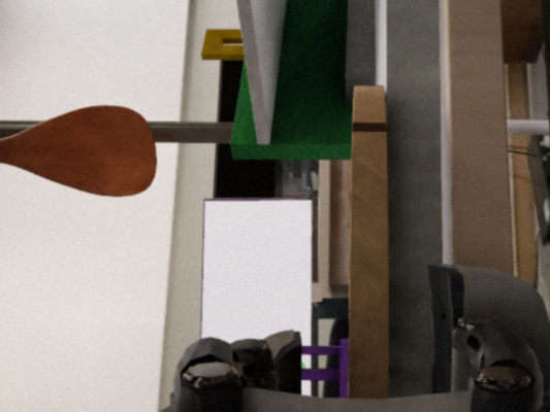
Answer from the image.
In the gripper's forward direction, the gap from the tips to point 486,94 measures 1.3 inches.
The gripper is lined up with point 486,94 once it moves 1.4 inches right and 2.8 inches up.
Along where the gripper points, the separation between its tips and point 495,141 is 1.1 inches.
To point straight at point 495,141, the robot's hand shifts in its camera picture up.
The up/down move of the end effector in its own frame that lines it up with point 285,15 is 5.9 inches up.
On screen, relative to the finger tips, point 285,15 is higher.
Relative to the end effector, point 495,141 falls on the right.
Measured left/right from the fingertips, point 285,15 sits 2.6 inches left.
